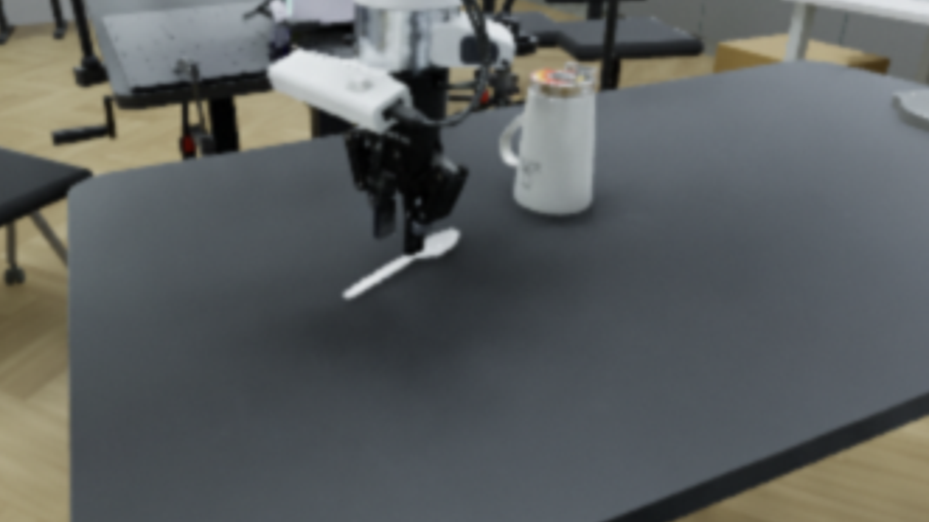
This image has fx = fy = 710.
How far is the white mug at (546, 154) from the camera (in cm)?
77.9
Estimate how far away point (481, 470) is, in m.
0.455
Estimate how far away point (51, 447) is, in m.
1.513
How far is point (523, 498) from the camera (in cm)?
43.3
